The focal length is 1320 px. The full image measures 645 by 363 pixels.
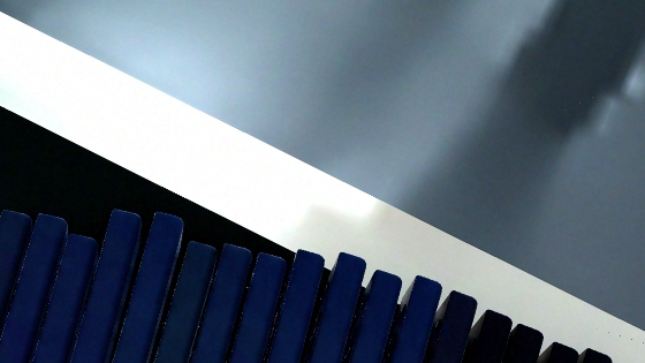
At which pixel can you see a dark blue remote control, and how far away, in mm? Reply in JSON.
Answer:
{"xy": [105, 316], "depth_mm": 580}

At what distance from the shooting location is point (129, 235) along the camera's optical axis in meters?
0.597

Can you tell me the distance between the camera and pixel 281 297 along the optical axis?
2.034 feet

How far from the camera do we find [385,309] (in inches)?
23.64

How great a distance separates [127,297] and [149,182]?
6.0 centimetres

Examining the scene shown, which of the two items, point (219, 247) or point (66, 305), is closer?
point (66, 305)

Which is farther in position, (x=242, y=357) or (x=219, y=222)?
(x=219, y=222)

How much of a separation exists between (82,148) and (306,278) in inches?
5.30

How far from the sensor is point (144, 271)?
59.1 cm

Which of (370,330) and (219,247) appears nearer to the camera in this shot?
(370,330)

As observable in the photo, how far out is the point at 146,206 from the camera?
64.1 centimetres

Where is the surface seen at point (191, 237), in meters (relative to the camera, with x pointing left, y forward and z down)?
(0.063, 0.638, 0.027)

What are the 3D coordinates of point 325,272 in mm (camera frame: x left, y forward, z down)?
(-1, 641, 44)

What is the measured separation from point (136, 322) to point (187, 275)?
0.102 feet

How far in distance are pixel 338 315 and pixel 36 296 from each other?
134mm

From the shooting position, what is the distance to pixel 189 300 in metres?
0.588

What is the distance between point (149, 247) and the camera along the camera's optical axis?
596mm

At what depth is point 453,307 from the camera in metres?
0.606
